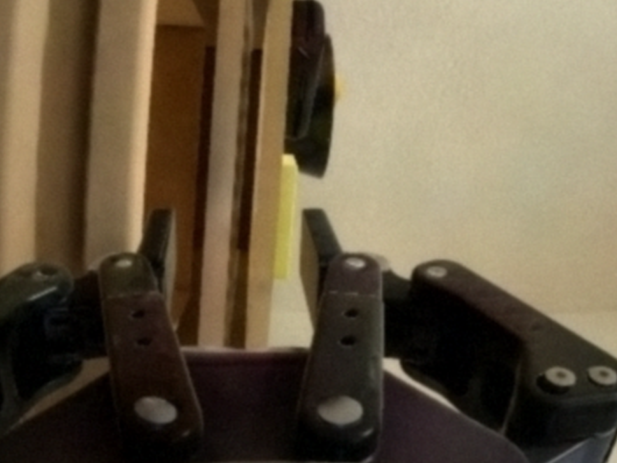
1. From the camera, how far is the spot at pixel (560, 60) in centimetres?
Around 109.9 centimeters.
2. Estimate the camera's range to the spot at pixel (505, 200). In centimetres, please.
The spot at pixel (505, 200) sits about 113.7 centimeters away.
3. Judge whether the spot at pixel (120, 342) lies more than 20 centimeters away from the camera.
No
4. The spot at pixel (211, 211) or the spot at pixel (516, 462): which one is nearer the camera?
the spot at pixel (516, 462)
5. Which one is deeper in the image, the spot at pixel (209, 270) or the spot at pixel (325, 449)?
I'd go with the spot at pixel (209, 270).
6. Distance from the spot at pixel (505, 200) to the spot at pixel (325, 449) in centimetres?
My estimate is 113.3 centimeters.
